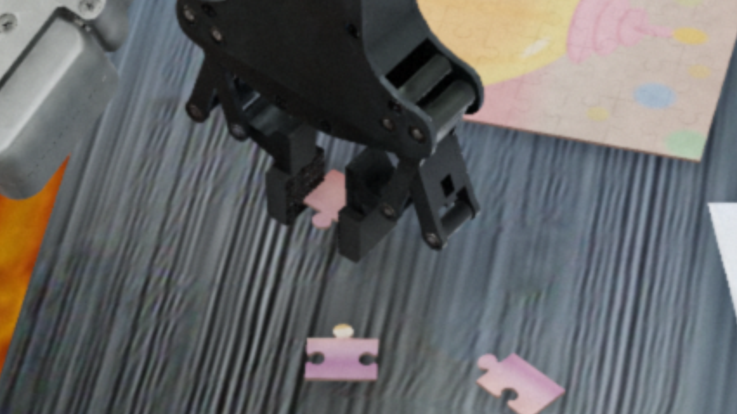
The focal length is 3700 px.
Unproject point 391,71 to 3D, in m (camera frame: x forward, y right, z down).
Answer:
(1.038, 0.006, -0.038)

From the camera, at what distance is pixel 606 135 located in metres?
1.140

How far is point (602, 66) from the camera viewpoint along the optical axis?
1.162m

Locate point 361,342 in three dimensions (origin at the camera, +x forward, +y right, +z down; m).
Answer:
(1.081, -0.002, 0.039)

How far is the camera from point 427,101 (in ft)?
3.348

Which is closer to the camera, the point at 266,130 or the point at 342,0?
the point at 342,0

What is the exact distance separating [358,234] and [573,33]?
14.5 cm

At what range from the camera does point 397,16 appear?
1.010 metres

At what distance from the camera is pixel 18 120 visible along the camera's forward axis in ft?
2.927

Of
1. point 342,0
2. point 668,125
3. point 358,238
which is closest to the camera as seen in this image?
point 342,0

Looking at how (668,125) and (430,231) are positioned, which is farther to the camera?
(668,125)

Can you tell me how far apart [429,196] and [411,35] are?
4.7 centimetres

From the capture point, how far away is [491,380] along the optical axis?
107.0 centimetres

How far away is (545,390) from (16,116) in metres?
0.233

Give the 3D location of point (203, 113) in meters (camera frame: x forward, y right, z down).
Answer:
(1.074, -0.048, -0.027)

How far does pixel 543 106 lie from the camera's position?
1150 millimetres

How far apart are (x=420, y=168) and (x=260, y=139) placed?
0.211 feet

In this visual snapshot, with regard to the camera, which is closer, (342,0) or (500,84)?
(342,0)

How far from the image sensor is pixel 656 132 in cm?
114.1

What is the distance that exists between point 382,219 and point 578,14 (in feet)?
0.469

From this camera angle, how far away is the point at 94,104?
35.79 inches

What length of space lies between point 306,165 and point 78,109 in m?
0.178

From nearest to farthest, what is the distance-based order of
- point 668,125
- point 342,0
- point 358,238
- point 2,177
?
1. point 2,177
2. point 342,0
3. point 358,238
4. point 668,125
